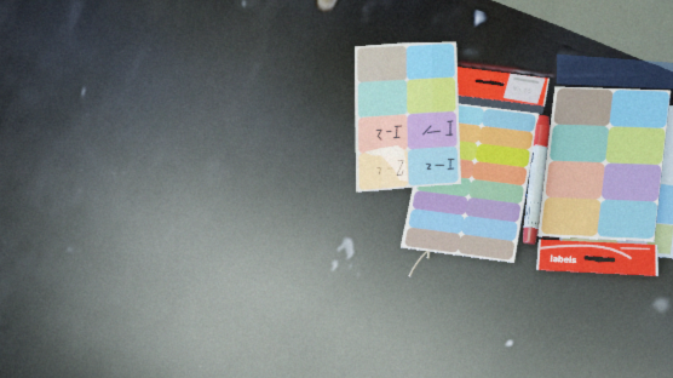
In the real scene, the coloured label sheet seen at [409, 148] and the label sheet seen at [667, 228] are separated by one foot, point to point.
